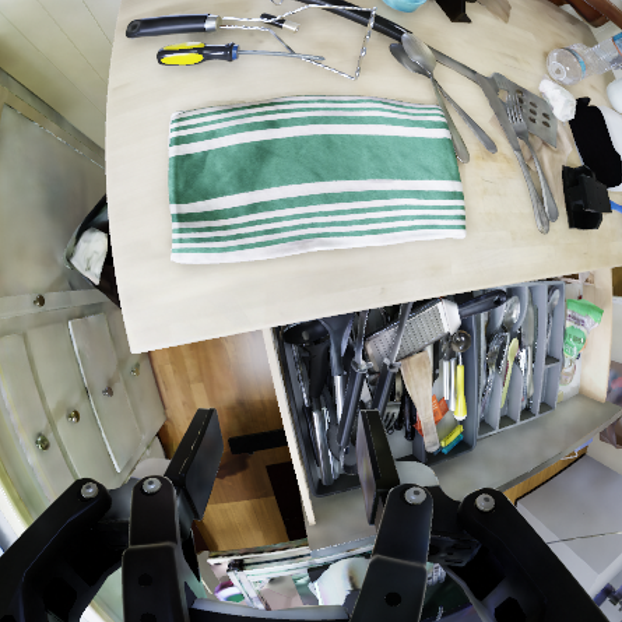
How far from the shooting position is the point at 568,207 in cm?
34.7

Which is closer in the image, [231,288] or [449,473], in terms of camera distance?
[231,288]

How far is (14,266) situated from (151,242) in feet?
1.709

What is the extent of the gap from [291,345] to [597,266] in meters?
0.544

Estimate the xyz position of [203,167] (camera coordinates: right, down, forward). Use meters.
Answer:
(-0.108, -0.147, 0.285)

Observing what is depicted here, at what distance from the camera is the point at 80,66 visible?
0.475 meters

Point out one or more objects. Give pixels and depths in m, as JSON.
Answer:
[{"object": "slotted metal spatula", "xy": [551, 136], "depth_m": 0.321}, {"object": "green striped towel", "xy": [302, 203], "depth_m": 0.303}, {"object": "black handled masher", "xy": [200, 20], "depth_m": 0.243}]

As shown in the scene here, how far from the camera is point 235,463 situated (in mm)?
1265

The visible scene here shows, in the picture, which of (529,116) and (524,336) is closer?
(529,116)

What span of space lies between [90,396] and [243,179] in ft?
2.487

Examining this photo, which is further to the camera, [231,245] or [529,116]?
[529,116]

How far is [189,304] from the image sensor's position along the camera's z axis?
0.303 meters

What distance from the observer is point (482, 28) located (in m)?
0.314

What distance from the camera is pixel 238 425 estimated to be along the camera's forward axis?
1252mm

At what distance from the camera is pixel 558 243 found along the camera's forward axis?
0.357 metres

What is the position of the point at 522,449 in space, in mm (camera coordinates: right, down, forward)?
(438, 278, 506)

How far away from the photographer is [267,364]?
1.246 meters

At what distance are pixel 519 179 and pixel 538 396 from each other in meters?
0.477
